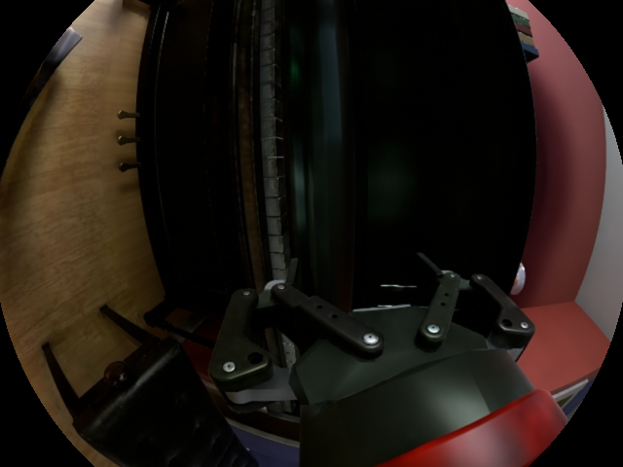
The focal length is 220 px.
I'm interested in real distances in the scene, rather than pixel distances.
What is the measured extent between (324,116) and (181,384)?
57.9cm

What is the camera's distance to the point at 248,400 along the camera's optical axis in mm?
63

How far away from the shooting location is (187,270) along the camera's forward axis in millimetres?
758

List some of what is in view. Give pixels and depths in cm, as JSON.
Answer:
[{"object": "white key", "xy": [272, 71], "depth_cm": 20.5}, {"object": "black bench", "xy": [167, 420], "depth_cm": 28.4}]

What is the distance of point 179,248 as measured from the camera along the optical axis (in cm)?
73.1

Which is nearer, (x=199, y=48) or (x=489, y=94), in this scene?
(x=489, y=94)

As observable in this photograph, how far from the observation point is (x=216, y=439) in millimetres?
433

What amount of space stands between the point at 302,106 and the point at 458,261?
0.566 meters

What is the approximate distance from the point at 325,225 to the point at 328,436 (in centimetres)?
19.5

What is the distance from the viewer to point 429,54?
1.195 ft

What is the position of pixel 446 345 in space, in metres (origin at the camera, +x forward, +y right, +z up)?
(0.066, 0.052, -0.044)

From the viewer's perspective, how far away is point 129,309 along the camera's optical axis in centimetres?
63.5

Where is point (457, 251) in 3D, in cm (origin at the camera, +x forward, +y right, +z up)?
(50.6, 39.6, -4.9)

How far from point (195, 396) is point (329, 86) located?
0.670 metres

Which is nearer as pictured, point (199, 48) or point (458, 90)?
point (458, 90)

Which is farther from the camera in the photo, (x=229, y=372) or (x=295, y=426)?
(x=295, y=426)

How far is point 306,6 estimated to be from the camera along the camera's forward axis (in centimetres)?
14.2

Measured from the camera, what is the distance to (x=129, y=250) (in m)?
0.657
